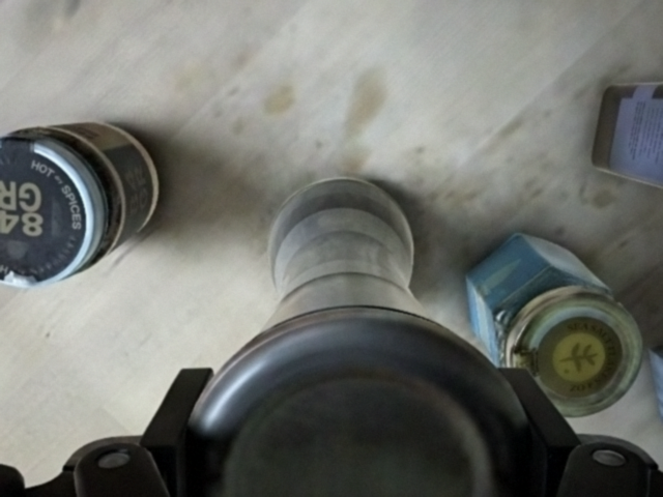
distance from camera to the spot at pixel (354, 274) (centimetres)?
16.9 centimetres
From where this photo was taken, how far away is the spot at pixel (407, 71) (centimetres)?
30.0 centimetres
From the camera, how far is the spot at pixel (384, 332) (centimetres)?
11.4 centimetres
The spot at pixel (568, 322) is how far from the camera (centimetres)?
24.4 centimetres
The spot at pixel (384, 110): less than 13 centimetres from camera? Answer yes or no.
no
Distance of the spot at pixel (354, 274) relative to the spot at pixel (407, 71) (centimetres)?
15.9 centimetres
